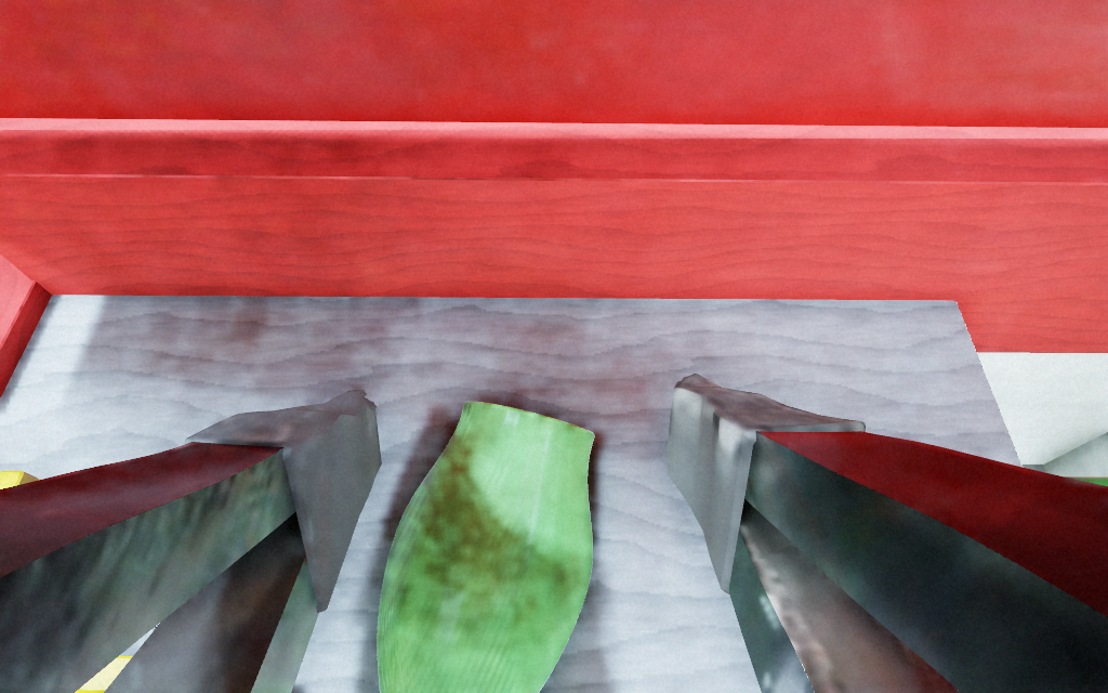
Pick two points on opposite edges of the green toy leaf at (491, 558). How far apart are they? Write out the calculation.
True size ≈ 3.3 cm
Edge pixels: (393, 540), (590, 576)
Size in the image = sqrt((590 - 393)^2 + (576 - 540)^2) = 200 px
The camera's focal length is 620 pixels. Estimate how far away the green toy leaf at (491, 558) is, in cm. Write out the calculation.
Depth = focal length * true size / size in the image = 620 * 3.3 / 200 = 10.2 cm
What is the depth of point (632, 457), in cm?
11.4
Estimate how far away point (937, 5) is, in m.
0.08
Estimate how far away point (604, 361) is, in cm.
12.5
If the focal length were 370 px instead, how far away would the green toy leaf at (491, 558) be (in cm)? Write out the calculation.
Depth = focal length * true size / size in the image = 370 * 3.3 / 200 = 6.1 cm
